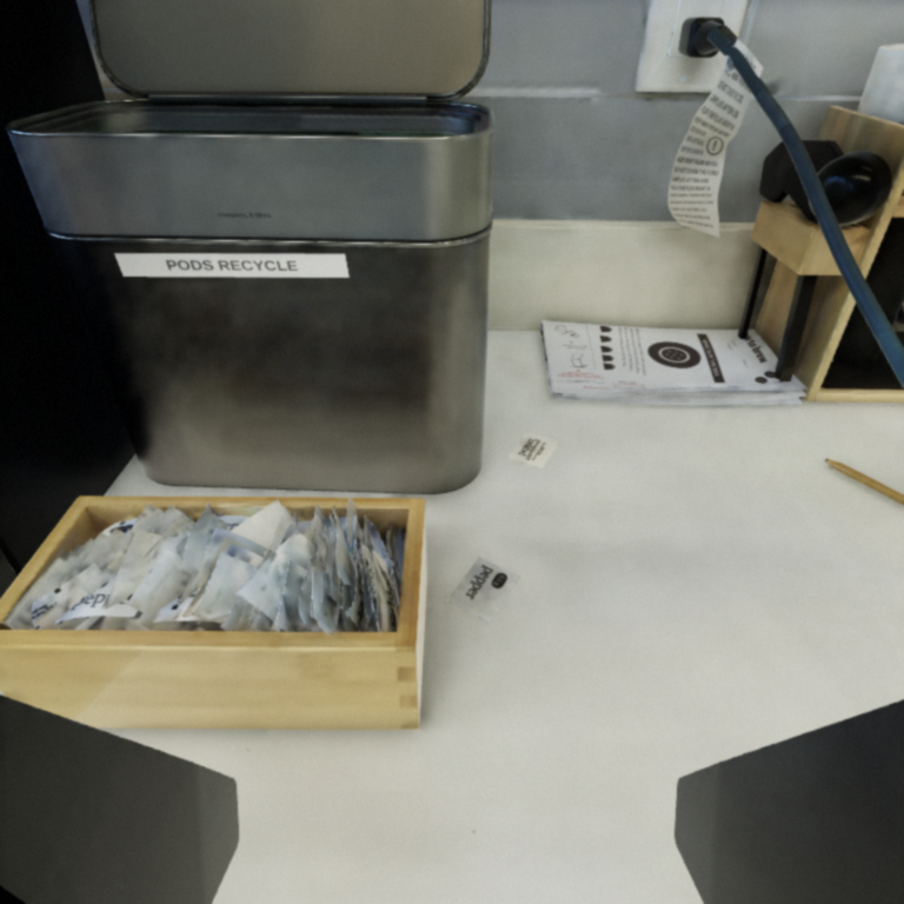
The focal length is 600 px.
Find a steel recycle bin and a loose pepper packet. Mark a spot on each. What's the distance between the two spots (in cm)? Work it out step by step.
Steel recycle bin: at (325, 280), depth ≈ 31.3 cm
Loose pepper packet: at (494, 584), depth ≈ 33.7 cm
Gap in the image plane ≈ 18.6 cm
Depth gap = 33.7 − 31.3 = 2.4 cm
Distance = √(gap in the image plane² + depth gap²) = √(18.6² + 2.4²) = 18.8 cm
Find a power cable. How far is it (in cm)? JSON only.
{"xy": [831, 234], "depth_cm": 32.5}
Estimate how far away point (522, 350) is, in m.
0.564
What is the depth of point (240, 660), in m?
0.239
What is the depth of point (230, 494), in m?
0.399
